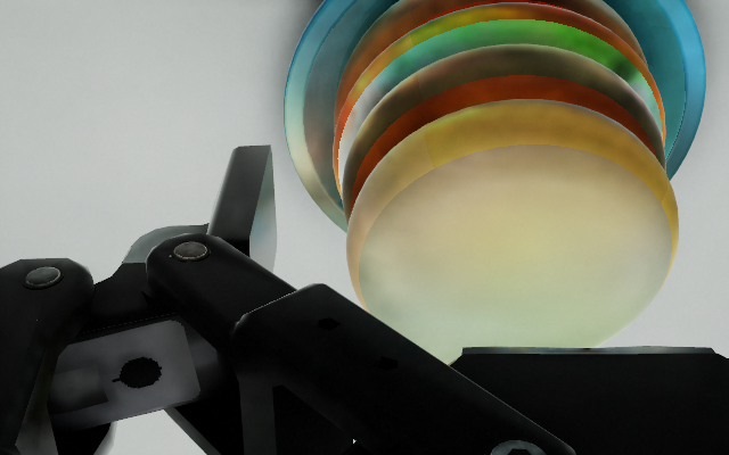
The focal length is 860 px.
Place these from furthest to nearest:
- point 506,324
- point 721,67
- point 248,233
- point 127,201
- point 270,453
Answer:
point 127,201, point 721,67, point 506,324, point 248,233, point 270,453

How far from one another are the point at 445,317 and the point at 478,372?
6.7 cm

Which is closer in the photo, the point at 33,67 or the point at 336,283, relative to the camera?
the point at 33,67

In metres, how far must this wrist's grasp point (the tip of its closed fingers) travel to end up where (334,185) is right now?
0.05

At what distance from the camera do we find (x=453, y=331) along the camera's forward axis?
166 millimetres

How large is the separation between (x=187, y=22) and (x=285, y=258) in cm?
7.5

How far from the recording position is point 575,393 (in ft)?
0.30

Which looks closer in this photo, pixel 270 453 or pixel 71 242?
pixel 270 453

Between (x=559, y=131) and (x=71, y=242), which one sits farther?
(x=71, y=242)

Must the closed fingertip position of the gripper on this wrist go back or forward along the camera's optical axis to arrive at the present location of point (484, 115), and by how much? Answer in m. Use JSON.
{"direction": "back", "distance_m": 0.025}

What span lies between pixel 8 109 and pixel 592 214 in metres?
0.15

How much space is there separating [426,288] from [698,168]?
10.4 cm

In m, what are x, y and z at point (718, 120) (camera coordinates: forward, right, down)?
(0.215, 0.089, -0.027)

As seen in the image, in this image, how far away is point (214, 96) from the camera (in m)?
0.21

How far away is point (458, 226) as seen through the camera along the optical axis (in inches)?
5.87

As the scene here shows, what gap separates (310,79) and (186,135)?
0.04m

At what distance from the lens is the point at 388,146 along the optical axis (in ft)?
0.53

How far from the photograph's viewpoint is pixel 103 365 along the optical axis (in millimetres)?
112

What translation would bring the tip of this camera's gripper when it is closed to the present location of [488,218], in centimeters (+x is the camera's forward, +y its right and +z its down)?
(-2.2, -0.5, 1.2)

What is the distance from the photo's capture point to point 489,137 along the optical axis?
0.466ft

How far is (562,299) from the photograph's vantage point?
161 mm

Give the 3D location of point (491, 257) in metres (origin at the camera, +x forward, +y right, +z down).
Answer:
(0.154, 0.023, 0.005)

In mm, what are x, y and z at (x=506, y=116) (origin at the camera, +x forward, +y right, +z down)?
(144, 24, -19)

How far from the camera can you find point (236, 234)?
12.3 cm

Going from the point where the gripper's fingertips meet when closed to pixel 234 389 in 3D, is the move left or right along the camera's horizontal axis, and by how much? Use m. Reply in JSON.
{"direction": "left", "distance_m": 0.045}

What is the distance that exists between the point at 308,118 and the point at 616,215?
0.08 m

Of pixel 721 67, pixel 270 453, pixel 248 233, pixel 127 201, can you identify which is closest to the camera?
pixel 270 453
